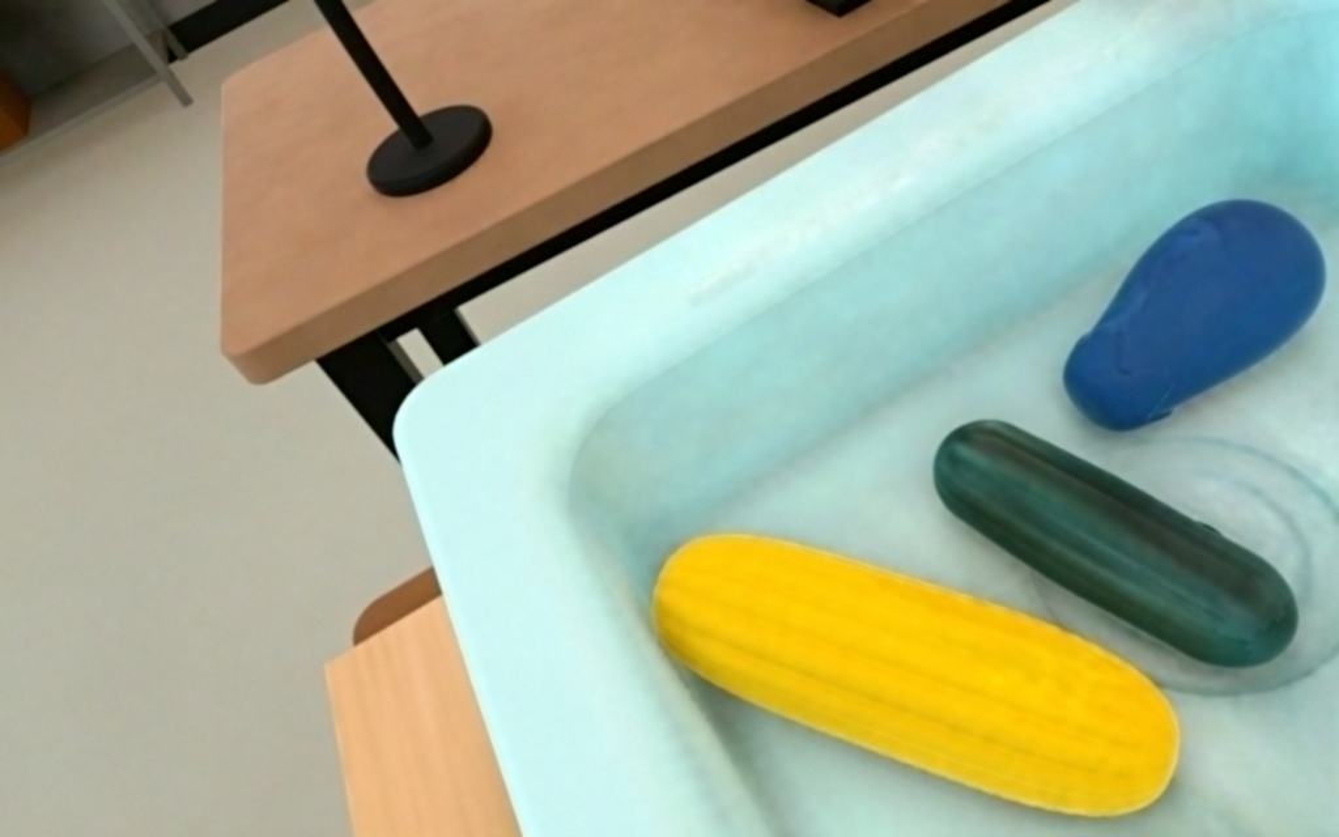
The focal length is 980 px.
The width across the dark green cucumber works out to 23mm.
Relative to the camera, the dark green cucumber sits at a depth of 179mm.
